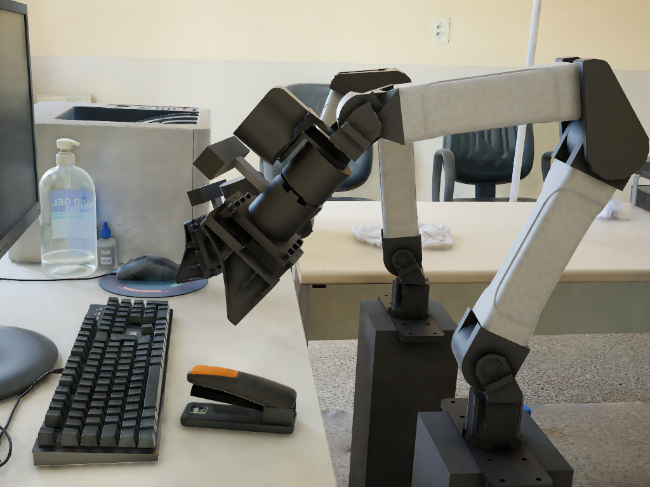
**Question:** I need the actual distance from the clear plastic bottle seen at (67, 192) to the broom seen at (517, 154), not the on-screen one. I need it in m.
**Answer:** about 1.21 m

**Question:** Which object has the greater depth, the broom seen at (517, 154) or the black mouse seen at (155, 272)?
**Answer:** the broom

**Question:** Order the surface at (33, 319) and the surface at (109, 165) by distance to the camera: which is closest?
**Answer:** the surface at (33, 319)

